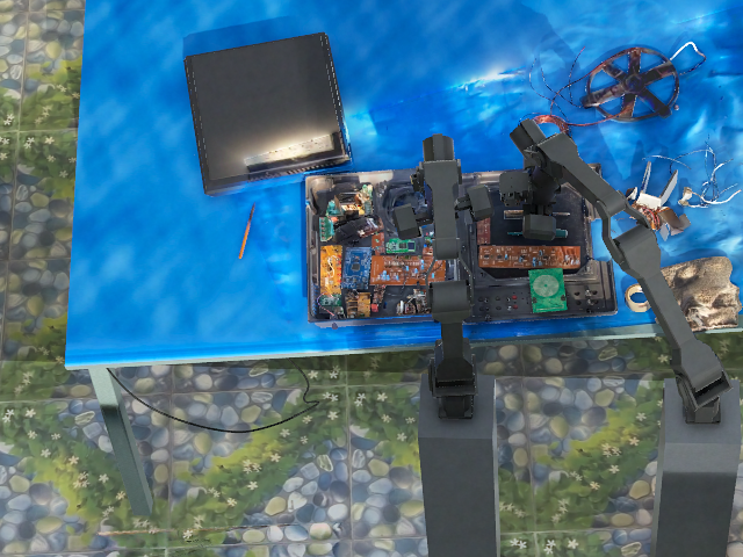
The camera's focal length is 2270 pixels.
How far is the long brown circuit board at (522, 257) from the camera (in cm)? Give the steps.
Real size ≈ 19.9 cm
Edges: (478, 257), (580, 257)
Apparent size = 580 - 478 = 102 px
Distance = focal length · real size / apparent size = 2270 · 19.9 / 102 = 442.9 cm
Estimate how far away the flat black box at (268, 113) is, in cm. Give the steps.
Real size ≈ 30.6 cm
Edges: (194, 127), (341, 101)
Apparent size = √((341 - 194)² + (127 - 101)²) = 149 px
Distance = focal length · real size / apparent size = 2270 · 30.6 / 149 = 466.2 cm
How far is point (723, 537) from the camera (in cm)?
449.9
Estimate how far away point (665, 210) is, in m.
4.474
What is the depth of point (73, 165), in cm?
553.1
